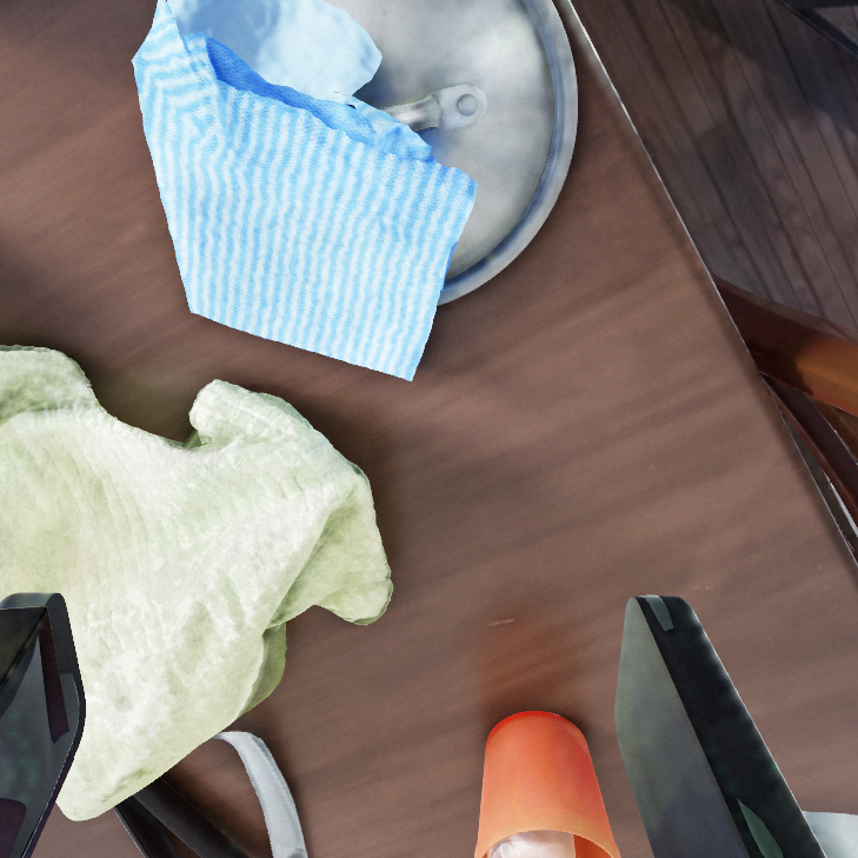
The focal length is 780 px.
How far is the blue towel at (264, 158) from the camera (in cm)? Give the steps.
True size ≈ 14.6 cm
Opposite edges: (143, 118), (464, 225)
Apparent size = √((464 − 143)² + (225 − 118)²) = 338 px
Depth = focal length × true size ÷ apparent size = 780 × 14.6 ÷ 338 = 33.7 cm
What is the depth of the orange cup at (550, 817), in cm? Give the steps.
True size ≈ 6.8 cm
Opposite edges: (480, 810), (609, 823)
Apparent size = √((609 − 480)² + (823 − 810)²) = 130 px
Depth = focal length × true size ÷ apparent size = 780 × 6.8 ÷ 130 = 40.8 cm
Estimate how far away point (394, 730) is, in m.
0.487
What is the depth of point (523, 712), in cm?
46.9
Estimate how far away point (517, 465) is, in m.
0.421
